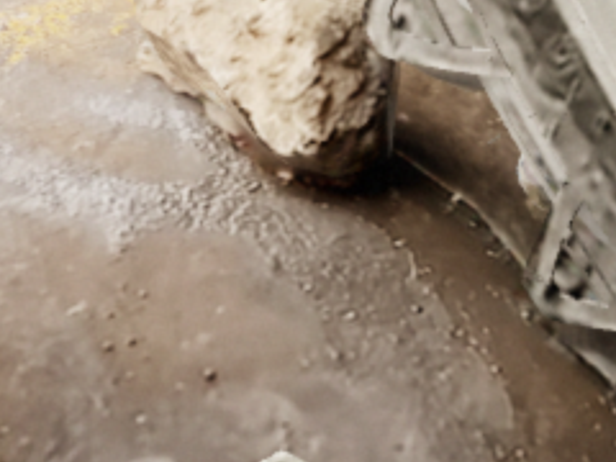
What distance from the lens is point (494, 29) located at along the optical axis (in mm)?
244

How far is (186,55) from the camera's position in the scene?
1.129ft

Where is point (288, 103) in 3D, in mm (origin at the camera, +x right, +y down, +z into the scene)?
(-9, -63, 320)

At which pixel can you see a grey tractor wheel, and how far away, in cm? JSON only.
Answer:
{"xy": [532, 37], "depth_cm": 23.6}

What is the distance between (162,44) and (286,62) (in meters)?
0.083

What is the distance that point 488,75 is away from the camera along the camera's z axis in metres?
0.263

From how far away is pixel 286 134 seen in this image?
32.1 cm

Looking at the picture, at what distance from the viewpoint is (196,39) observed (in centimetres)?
33.7

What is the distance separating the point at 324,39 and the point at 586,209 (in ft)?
0.496

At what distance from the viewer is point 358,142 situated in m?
0.327

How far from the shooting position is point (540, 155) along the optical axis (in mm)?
260

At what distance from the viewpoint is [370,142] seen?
33.3 cm

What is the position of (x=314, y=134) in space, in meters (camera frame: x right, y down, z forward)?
(0.003, -0.047, 0.318)

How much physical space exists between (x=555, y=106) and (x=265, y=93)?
144mm
